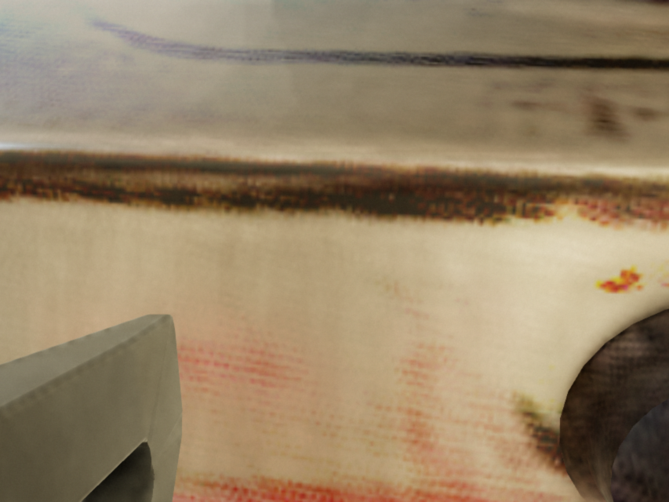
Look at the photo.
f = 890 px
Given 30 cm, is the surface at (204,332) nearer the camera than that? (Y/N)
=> Y
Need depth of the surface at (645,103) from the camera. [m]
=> In camera coordinates, the surface at (645,103) has a depth of 0.161 m.
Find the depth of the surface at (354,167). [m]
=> In this image, the depth of the surface at (354,167) is roughly 0.154 m.
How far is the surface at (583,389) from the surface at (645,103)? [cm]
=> A straight line from the surface at (583,389) to the surface at (645,103) would be 5.4 cm long.
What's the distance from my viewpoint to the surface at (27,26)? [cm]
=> In camera coordinates, the surface at (27,26) has a depth of 18.0 cm.
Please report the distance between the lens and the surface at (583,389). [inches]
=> From the viewpoint of this photo, the surface at (583,389) is 6.5 in away.
